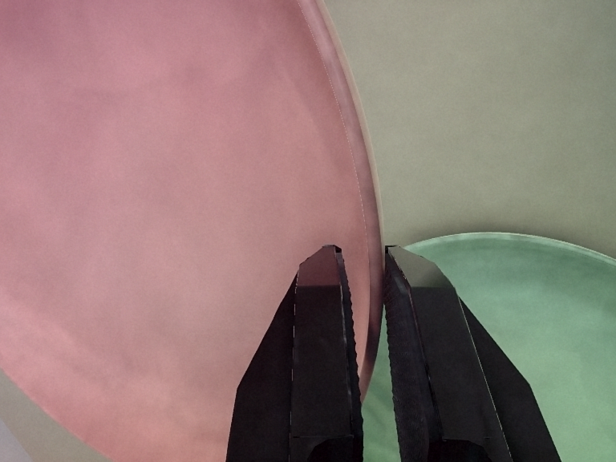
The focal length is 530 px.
Q1. Camera distance of point (2,150) in cm?
A1. 17.7

Q2. Camera distance of point (83,271) in cm?
A2. 18.2

Q3. Camera distance of point (569,70) in cm?
A3. 19.2

Q4. Camera distance of point (119,122) in cm?
A4. 14.0

Q5. Camera distance of point (598,394) in cm?
A5. 23.7

Q6. Camera distance of point (107,10) in cm?
A6. 12.5

Q7. distance camera point (414,315)
[cm]
A7. 7.1

Q8. Point (119,122) to point (2,150), how far in cm?
A8. 6.3

